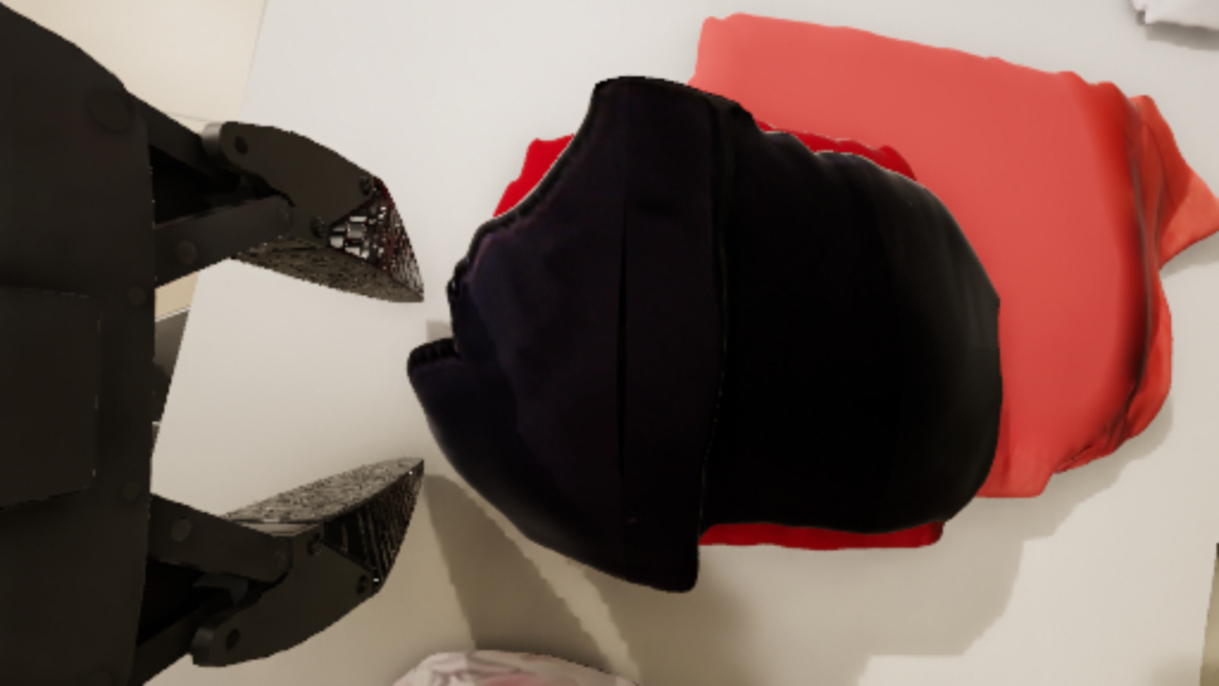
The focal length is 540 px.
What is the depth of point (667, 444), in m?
0.134
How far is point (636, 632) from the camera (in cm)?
20.5
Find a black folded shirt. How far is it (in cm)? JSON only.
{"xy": [822, 313], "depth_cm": 14.8}
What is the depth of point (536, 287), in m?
0.146
